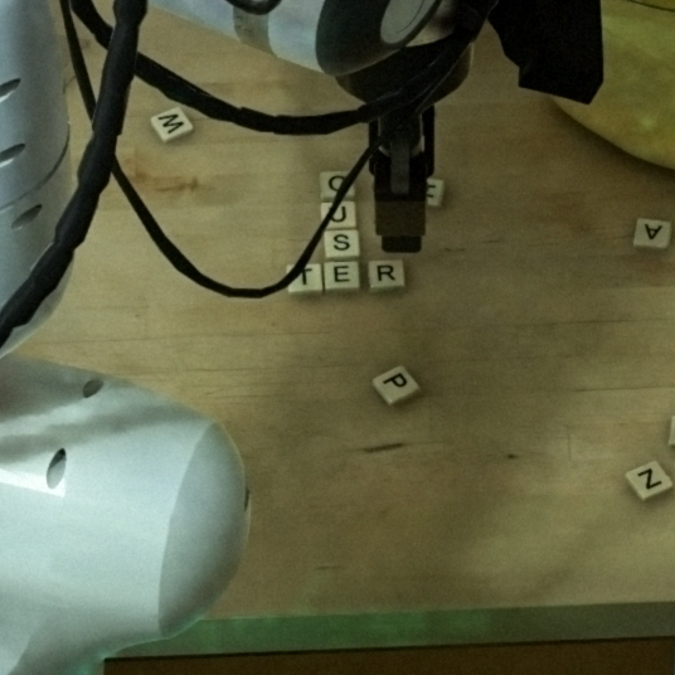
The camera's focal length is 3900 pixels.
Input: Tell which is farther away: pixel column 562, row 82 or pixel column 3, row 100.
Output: pixel column 562, row 82
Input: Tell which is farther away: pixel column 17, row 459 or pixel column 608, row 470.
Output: pixel column 608, row 470
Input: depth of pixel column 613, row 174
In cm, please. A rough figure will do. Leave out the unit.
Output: 218
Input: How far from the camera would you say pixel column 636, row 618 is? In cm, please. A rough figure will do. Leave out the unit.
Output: 200
